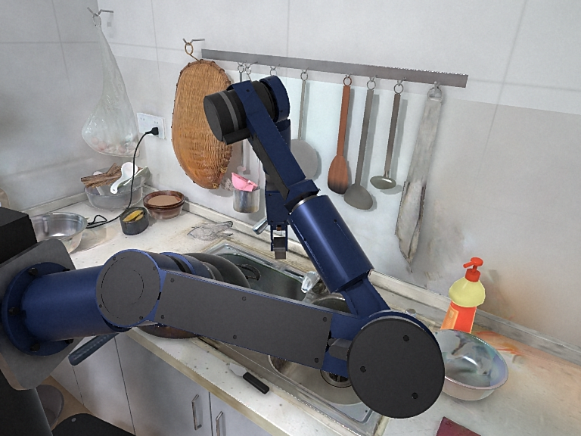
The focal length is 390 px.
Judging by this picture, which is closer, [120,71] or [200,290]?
[200,290]

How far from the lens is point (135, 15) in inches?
57.68

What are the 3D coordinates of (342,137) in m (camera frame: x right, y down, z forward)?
(0.152, -0.236, 1.128)

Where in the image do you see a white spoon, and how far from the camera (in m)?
(126,166), 1.668 m

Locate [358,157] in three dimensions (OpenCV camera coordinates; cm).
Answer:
(19.6, -17.2, 110.5)

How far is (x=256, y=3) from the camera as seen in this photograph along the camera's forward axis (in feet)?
3.81

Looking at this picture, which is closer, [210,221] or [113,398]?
[113,398]

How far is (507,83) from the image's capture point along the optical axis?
0.88 metres

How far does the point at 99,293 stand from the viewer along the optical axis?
42.5cm

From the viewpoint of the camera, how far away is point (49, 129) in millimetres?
1542

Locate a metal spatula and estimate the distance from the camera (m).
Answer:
(360, 199), 1.165 m

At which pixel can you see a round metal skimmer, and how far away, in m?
[301, 154], 1.230 m

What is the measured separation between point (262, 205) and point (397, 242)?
51.8 cm

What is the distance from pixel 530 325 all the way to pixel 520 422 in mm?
298

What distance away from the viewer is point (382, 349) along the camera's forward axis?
304 millimetres

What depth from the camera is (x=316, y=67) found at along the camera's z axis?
3.675 feet

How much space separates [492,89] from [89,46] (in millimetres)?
1519

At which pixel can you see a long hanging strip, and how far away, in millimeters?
(414, 206), 1082 millimeters

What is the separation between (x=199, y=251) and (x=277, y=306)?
1.07 metres

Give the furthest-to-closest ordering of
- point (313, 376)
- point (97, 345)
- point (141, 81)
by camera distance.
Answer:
point (141, 81) > point (313, 376) > point (97, 345)

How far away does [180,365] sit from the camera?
0.95 meters

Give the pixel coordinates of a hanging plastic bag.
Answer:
(122, 138)
